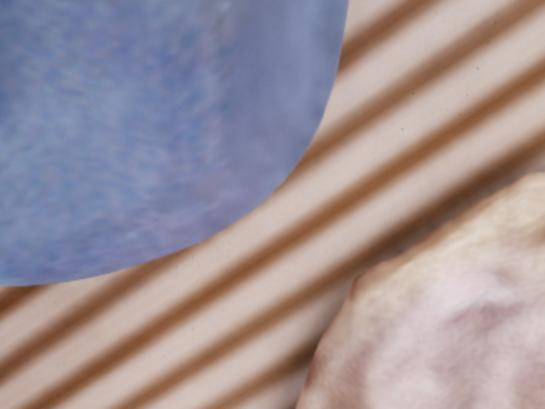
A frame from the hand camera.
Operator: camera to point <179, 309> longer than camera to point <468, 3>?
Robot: Yes
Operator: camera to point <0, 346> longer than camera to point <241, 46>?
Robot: Yes
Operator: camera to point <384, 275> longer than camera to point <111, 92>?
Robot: Yes
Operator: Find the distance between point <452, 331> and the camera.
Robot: Roughly 190 mm
